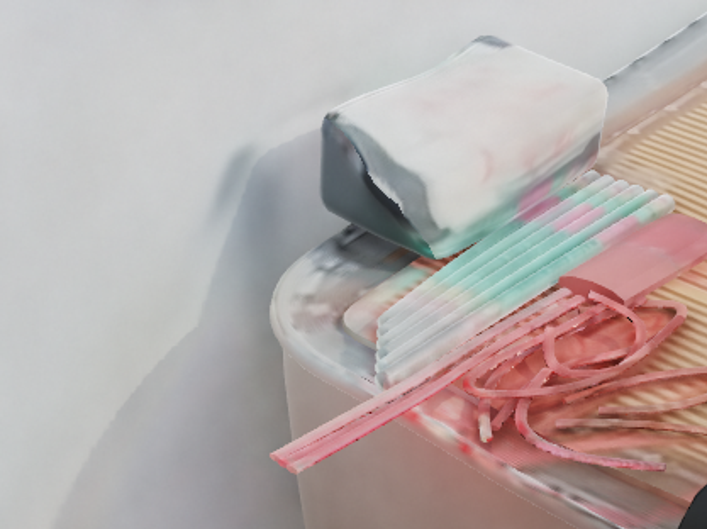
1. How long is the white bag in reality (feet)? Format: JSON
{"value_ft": 0.7}
